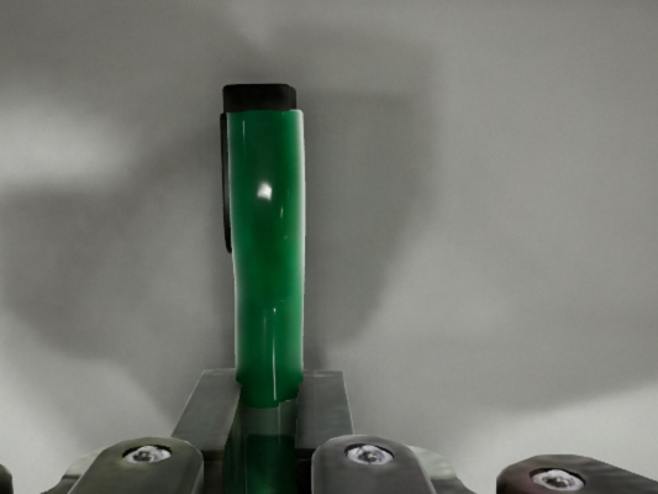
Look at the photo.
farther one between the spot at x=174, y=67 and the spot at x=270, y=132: The spot at x=174, y=67.
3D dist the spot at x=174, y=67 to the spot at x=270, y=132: 1.4 in.
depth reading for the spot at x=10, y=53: 4.9 in.
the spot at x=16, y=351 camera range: 5.1 in.
